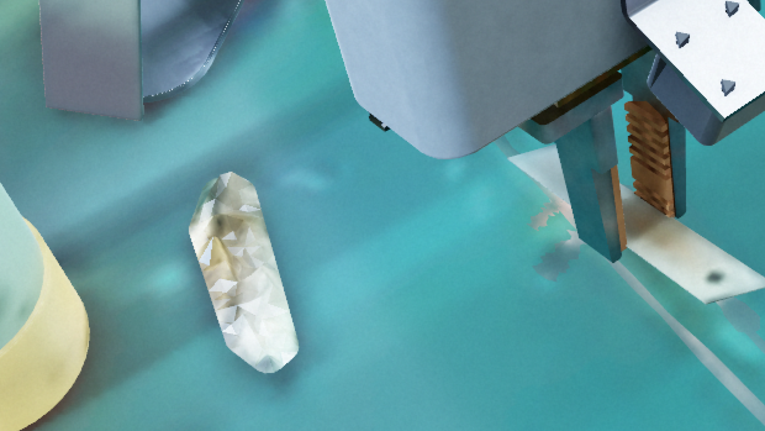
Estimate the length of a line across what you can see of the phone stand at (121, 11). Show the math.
Actual span: about 7.6 cm
Edge pixels: (39, 2), (231, 24)
Span in the image = sqrt((231 - 39)^2 + (24 - 2)^2) = 193 px
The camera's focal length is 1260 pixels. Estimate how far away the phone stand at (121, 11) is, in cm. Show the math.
Distance from the camera = focal length * actual span / span in the image = 1260 * 7.6 / 193 = 49.6 cm
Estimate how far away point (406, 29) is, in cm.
26.5
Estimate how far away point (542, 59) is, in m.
0.29
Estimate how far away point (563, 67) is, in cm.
29.4
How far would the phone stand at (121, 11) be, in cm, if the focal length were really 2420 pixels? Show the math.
Distance from the camera = focal length * actual span / span in the image = 2420 * 7.6 / 193 = 95.3 cm
